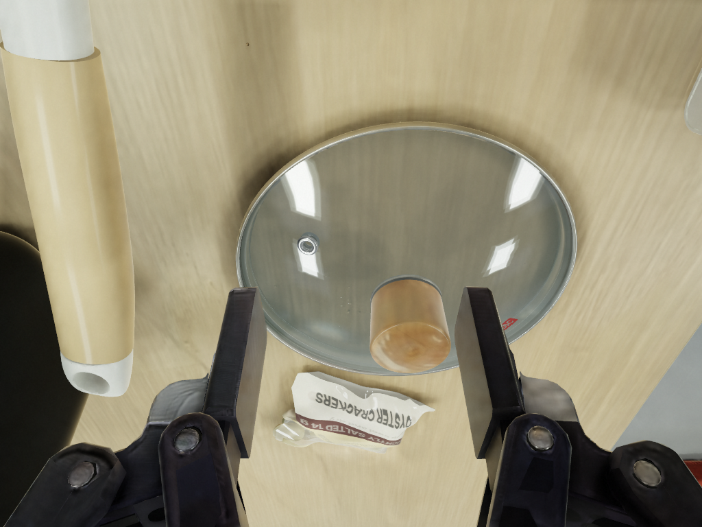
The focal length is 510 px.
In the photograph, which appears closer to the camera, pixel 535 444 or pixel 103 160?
pixel 535 444

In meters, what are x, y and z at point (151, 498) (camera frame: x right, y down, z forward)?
(-0.037, 0.044, 0.095)

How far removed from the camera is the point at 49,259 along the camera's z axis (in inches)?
5.86

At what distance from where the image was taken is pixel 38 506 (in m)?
0.088

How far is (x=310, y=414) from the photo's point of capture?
0.341 metres

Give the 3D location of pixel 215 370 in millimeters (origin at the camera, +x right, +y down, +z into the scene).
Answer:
(-30, 23, 111)

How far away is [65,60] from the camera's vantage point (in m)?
0.119

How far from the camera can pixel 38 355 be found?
0.763 ft

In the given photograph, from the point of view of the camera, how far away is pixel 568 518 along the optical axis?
3.95 inches

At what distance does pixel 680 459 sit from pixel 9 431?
0.775 feet

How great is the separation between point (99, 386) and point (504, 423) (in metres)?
0.152

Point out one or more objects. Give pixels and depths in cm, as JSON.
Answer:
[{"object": "glass pot lid", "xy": [404, 212], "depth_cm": 21.6}]

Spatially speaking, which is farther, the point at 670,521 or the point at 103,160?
the point at 103,160

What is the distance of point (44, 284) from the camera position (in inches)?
9.57

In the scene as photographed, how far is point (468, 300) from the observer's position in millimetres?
127

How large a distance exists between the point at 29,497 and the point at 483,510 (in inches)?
3.47

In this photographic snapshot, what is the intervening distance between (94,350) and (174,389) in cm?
7.7
